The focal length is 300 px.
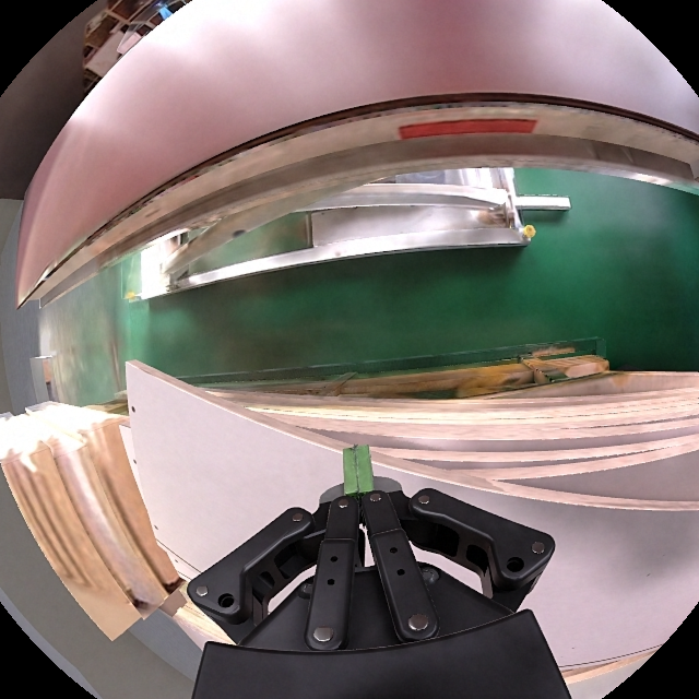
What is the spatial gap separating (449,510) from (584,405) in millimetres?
333

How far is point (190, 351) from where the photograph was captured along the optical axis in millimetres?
1480

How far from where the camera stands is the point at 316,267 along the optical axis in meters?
1.187

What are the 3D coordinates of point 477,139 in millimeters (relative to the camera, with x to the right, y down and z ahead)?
(187, -307, 329)

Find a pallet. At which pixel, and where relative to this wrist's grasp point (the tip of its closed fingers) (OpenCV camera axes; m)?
(506,372), offset (0.413, 0.002, 0.560)

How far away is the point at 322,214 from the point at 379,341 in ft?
1.847

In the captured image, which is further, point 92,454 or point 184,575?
point 92,454

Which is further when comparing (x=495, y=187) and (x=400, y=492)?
(x=495, y=187)

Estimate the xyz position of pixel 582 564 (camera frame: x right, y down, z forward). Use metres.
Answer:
(0.222, 0.204, 0.167)

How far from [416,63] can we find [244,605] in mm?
414

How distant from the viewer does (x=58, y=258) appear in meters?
0.477

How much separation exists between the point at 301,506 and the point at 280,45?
551mm

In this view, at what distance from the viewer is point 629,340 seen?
817mm

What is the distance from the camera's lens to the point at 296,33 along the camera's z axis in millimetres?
229

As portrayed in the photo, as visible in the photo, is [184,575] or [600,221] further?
[600,221]

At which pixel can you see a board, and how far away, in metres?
(664, 466), 0.148 metres

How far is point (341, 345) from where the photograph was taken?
1200 millimetres

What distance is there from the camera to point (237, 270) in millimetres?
1223

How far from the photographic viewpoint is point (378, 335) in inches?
45.16
